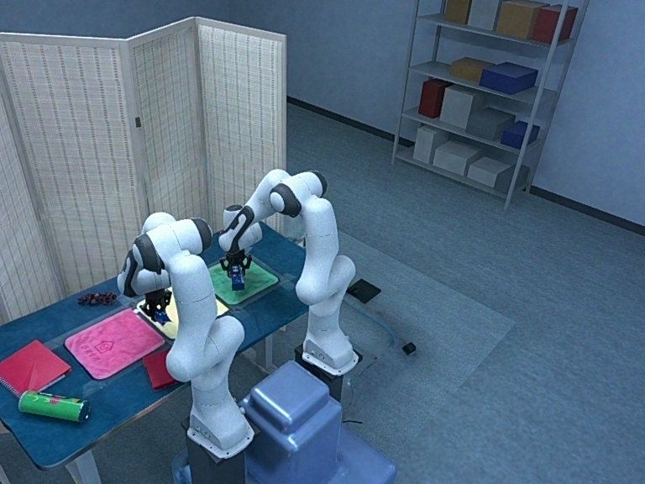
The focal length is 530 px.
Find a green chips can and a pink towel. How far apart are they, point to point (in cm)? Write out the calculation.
Green chips can: at (34, 400), depth ≈ 170.1 cm
Pink towel: at (103, 335), depth ≈ 203.9 cm
Offset in the image plane ≈ 17.1 cm
Depth offset = 203.9 - 170.1 = 33.8 cm
Total distance = sqrt(offset in the image plane^2 + depth offset^2) = sqrt(17.1^2 + 33.8^2) = 37.9 cm
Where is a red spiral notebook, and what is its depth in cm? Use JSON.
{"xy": [33, 367], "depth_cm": 187.3}
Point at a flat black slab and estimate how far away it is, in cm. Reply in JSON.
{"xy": [369, 291], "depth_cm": 351.9}
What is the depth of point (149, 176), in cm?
239.1
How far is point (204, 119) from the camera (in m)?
2.698
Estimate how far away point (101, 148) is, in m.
2.267
